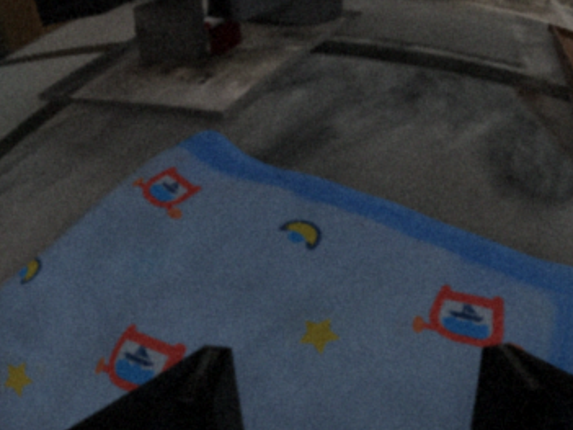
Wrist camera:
Which sits closer to the camera, point (479, 419) or point (260, 187), in this frame? Answer in JSON.
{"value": "point (479, 419)"}
What's the z-distance of point (355, 249) from the camera in mm? Answer in JSON.
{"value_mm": 167}
Which of point (433, 224) and point (453, 398) is at the greater distance from the camera? Answer in JSON.
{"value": "point (433, 224)"}
Find the real distance, not the image one, between point (260, 187) and point (453, 398). Measure in mm. Answer in JSON.
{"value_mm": 140}
What's the depth to point (346, 226) in mm? Answer in JSON.
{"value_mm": 177}
Point (479, 335) is less than 100 mm from camera, true? Answer in JSON.
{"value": false}
Could you work out the distance between point (346, 226) and point (479, 419) in mm? Answer in JSON.
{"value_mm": 113}
